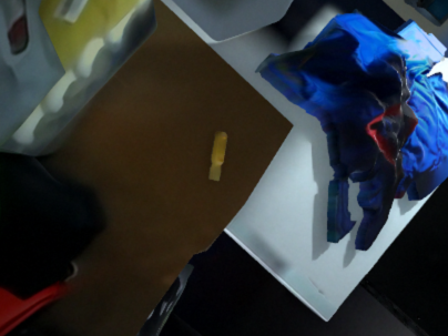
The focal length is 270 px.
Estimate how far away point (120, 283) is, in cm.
32.7
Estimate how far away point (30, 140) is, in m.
0.299
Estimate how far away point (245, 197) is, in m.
0.341
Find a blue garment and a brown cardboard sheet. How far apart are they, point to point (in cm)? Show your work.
Blue garment: pixel (356, 79), depth ≈ 32.8 cm
Brown cardboard sheet: pixel (99, 314), depth ≈ 32.4 cm
Offset in the image plane ≈ 41.5 cm
Depth offset = 32.8 − 32.4 = 0.4 cm
Straight-line distance = √(offset in the image plane² + depth offset²) = √(41.5² + 0.4²) = 41.5 cm
